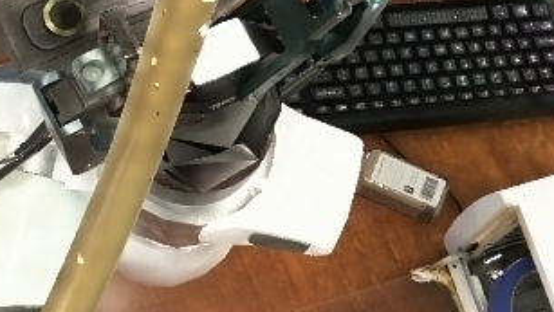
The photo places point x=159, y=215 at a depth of 61.2 cm.
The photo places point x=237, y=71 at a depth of 53.6 cm.
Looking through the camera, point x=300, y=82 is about 62.7 cm away.
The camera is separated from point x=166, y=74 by 21.6 cm.
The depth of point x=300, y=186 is 62.9 cm.
